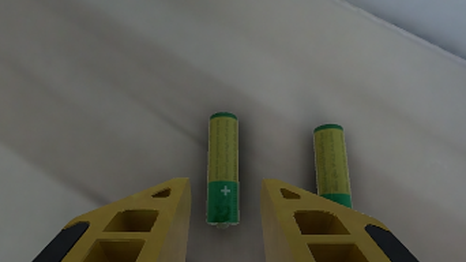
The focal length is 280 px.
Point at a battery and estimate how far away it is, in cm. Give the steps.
Position in the image: (220, 217)
Opposite edges: (222, 112), (222, 227)
Span in pixels = 227 - 112 = 115 px
Physical span ~ 5.0 cm
Depth = focal length * physical span / span in pixels = 280 * 5.0 / 115 = 12.2 cm
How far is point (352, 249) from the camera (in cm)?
6.4
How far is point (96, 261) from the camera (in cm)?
6.3
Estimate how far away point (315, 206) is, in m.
0.08
